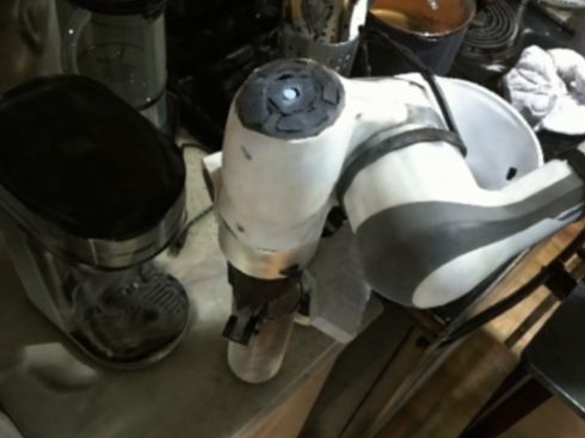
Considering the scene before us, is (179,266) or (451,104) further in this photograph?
(451,104)

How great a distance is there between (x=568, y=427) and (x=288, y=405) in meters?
1.07

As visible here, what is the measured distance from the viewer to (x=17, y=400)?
2.677ft

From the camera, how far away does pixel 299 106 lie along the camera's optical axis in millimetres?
424

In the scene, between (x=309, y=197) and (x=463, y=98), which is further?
(x=463, y=98)

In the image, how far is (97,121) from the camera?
2.194 ft

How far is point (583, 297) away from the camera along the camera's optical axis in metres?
1.00

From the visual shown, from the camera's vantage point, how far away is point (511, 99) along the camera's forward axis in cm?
114.8

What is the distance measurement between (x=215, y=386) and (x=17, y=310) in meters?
0.28

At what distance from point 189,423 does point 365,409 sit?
0.50 m

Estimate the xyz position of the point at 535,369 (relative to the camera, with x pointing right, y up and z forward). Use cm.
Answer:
(34.6, -21.4, 92.0)

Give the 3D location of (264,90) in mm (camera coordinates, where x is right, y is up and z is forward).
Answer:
(-18, 84, 433)

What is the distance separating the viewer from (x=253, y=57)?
3.749ft

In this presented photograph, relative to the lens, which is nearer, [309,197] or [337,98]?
[337,98]

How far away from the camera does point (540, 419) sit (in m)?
1.81

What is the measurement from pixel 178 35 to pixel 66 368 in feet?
1.68

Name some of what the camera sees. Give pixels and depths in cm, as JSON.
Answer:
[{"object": "coffee maker", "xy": [53, 178], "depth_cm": 62.5}]

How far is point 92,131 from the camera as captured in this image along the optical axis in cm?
66.0
